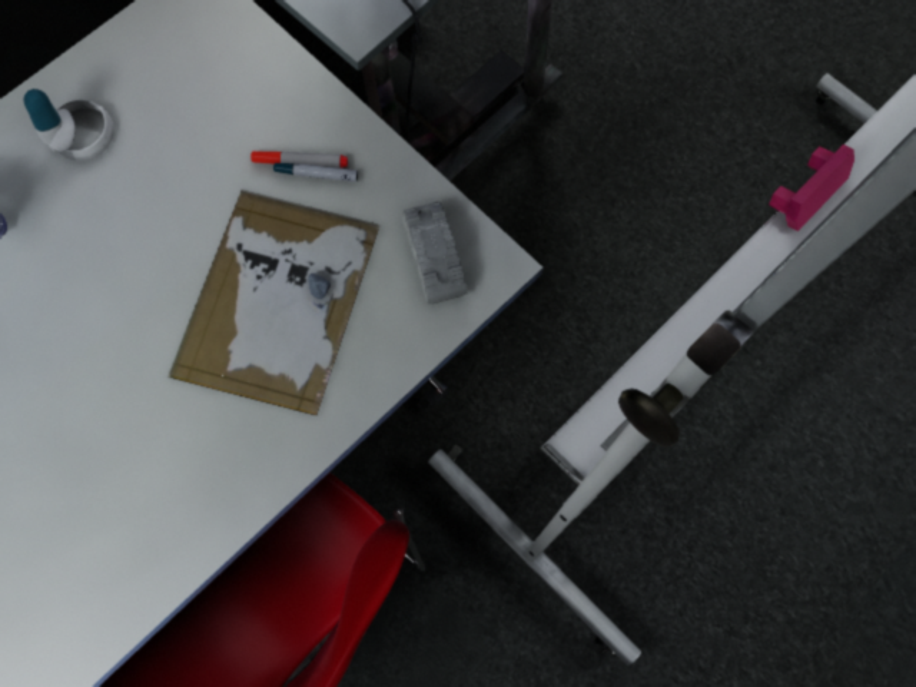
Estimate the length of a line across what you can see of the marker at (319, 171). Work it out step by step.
Actual size ≈ 9.3 cm
Edges: (293, 169), (357, 176)
Apparent size = √((357 − 293)² + (176 − 169)²) = 64 px
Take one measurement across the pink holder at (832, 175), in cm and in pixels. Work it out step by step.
Actual size ≈ 13.7 cm
Edges: (784, 214), (848, 147)
Apparent size = √((848 − 784)² + (214 − 147)²) = 93 px
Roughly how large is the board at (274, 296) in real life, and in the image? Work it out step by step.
Actual size ≈ 29.1 cm
Edges: (241, 396), (305, 204)
Apparent size = √((305 − 241)² + (396 − 204)²) = 202 px
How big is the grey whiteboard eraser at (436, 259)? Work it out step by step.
Actual size ≈ 13.8 cm
Edges: (421, 206), (448, 298)
Apparent size = √((448 − 421)² + (298 − 206)²) = 96 px
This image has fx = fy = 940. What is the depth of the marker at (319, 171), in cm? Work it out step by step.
Depth = focal length × actual size / apparent size = 940 × 9.3 / 64 = 136.6 cm
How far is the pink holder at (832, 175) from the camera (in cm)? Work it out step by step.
Depth = focal length × actual size / apparent size = 940 × 13.7 / 93 = 138.5 cm
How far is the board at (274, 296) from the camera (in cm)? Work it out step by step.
Depth = focal length × actual size / apparent size = 940 × 29.1 / 202 = 135.4 cm
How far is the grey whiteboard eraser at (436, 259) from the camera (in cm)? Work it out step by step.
Depth = focal length × actual size / apparent size = 940 × 13.8 / 96 = 135.1 cm
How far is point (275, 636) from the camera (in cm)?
147.2
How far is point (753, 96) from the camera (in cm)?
226.3
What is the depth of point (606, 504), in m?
1.953
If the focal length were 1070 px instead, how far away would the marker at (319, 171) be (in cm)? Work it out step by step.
Depth = focal length × actual size / apparent size = 1070 × 9.3 / 64 = 155.5 cm
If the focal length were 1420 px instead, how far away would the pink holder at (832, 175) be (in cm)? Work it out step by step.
Depth = focal length × actual size / apparent size = 1420 × 13.7 / 93 = 209.2 cm
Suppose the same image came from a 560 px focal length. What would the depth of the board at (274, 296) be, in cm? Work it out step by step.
Depth = focal length × actual size / apparent size = 560 × 29.1 / 202 = 80.7 cm
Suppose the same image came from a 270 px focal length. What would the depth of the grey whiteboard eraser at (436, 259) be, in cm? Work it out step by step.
Depth = focal length × actual size / apparent size = 270 × 13.8 / 96 = 38.8 cm
